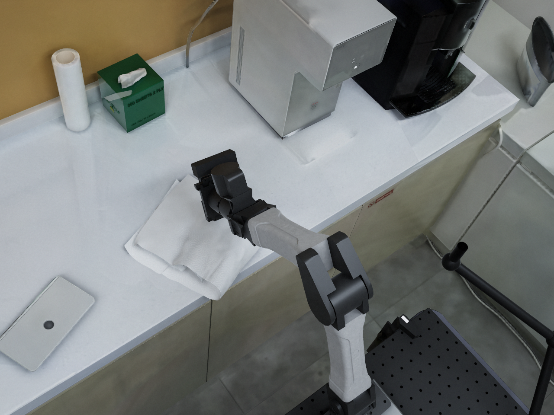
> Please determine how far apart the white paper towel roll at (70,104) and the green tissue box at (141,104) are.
0.16 metres.
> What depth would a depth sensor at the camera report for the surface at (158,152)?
1.46 metres.
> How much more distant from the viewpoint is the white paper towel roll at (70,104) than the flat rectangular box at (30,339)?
0.24 metres.
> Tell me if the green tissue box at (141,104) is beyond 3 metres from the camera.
No.
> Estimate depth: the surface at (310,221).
1.41 metres.
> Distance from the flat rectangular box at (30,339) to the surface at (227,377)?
0.99 metres.
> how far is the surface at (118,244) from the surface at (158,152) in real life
0.27 metres.
